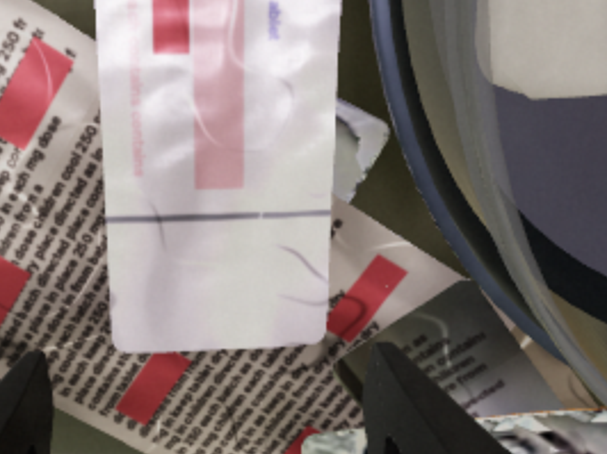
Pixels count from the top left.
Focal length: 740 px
the white blister strip located at (206, 215) depth (from camera): 14 cm
camera range to pixel (183, 167): 13 cm
camera-to-pixel (599, 69) distance: 13 cm
depth reading for pixel (274, 432): 16 cm
distance the white blister strip located at (206, 215) to pixel (69, 183): 3 cm
measured distance pixel (183, 167) to pixel (274, 432): 7 cm
distance from pixel (5, 49) to pixel (599, 69): 10 cm
